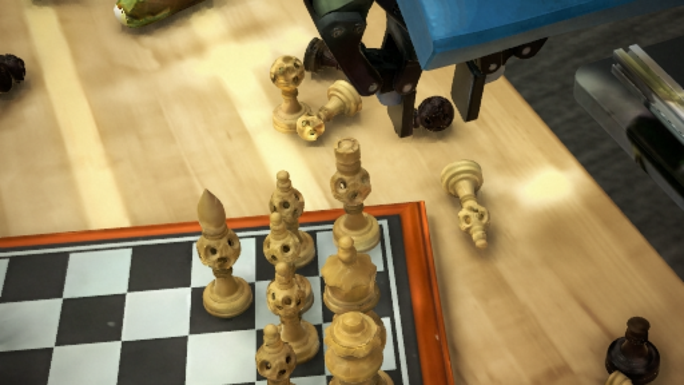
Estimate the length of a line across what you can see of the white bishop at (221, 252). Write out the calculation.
True span ≈ 2.5 cm
Edges: (199, 255), (241, 250)
Span in pixels = √((241 - 199)² + (255 - 250)²) = 42 px
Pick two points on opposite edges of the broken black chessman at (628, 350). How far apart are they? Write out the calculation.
True span ≈ 2.9 cm
Edges: (606, 350), (658, 350)
Span in pixels = 658 - 606 = 52 px
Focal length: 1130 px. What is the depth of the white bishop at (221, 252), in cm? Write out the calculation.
Distance from the camera = focal length × true span / span in pixels = 1130 × 2.5 / 42 = 67.3 cm
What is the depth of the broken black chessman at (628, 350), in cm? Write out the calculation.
Distance from the camera = focal length × true span / span in pixels = 1130 × 2.9 / 52 = 63.0 cm
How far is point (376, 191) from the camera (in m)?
0.78
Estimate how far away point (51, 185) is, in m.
0.81
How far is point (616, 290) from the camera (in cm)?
69.8
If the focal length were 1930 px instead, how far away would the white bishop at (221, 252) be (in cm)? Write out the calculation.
Distance from the camera = focal length × true span / span in pixels = 1930 × 2.5 / 42 = 114.9 cm
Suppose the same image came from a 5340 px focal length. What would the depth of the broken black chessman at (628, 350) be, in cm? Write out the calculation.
Distance from the camera = focal length × true span / span in pixels = 5340 × 2.9 / 52 = 297.8 cm
